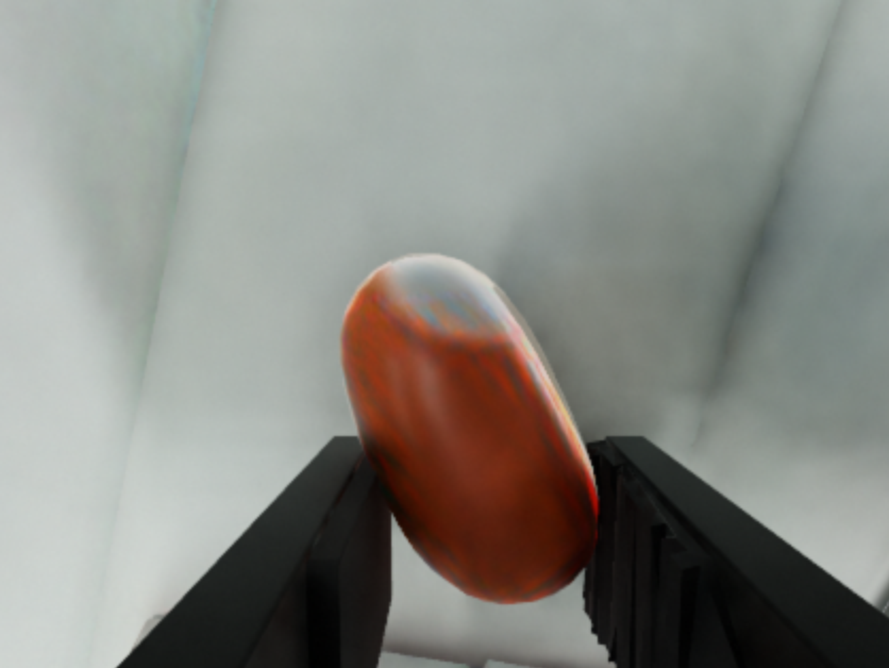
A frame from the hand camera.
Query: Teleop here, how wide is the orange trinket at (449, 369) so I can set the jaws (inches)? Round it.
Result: 1
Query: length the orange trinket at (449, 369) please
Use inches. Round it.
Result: 2
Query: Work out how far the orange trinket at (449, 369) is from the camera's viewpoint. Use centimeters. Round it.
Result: 8
